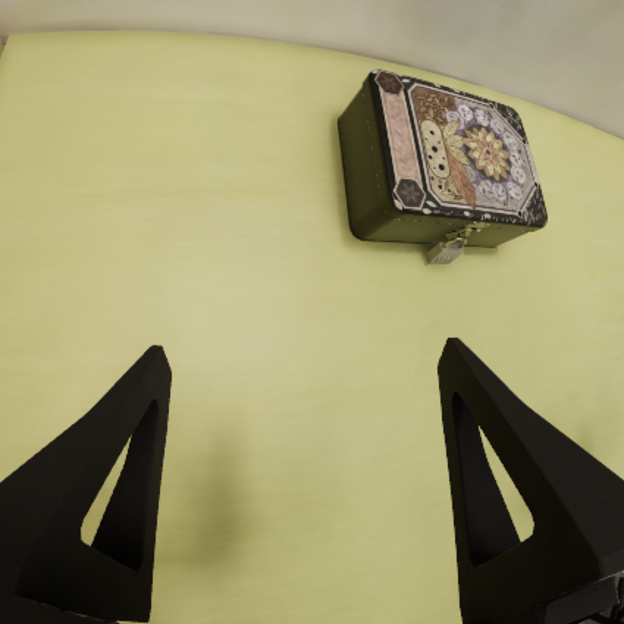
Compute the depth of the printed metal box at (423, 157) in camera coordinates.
292mm

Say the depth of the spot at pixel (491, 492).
100mm

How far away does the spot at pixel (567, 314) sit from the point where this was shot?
421mm

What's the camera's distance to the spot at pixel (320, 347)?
316mm

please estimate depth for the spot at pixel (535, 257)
415mm

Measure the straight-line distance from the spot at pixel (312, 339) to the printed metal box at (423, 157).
159mm

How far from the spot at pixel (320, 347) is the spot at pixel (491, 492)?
221mm

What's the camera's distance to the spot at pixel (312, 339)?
315mm

